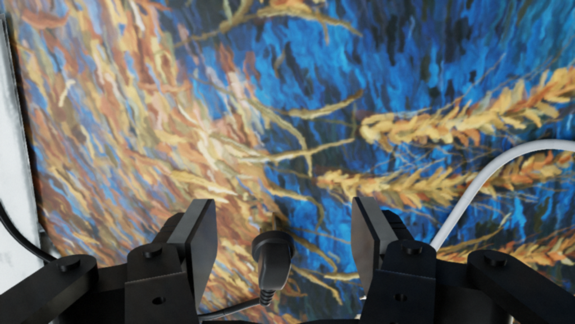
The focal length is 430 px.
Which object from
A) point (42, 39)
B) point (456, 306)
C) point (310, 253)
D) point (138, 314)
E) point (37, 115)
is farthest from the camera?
point (310, 253)

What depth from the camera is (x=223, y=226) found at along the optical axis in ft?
1.11

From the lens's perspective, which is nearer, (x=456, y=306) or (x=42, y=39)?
(x=456, y=306)

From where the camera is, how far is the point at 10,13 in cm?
26.6

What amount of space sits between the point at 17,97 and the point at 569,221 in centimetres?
40.8

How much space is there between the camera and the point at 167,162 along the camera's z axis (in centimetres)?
31.2

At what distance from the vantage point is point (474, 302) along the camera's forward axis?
10.1 cm

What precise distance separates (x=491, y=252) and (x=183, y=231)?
0.08m

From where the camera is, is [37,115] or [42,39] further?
[37,115]

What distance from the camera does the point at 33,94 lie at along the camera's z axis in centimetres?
29.0

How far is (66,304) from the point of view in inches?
3.72

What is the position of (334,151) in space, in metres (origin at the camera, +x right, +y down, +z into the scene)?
(0.033, -0.008, 0.308)

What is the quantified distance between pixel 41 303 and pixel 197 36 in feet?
0.70

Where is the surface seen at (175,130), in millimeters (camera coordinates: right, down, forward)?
(-78, -22, 302)

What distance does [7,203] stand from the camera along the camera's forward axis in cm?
32.2

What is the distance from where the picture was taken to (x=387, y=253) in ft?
0.35

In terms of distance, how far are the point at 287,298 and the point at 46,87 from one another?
0.24m
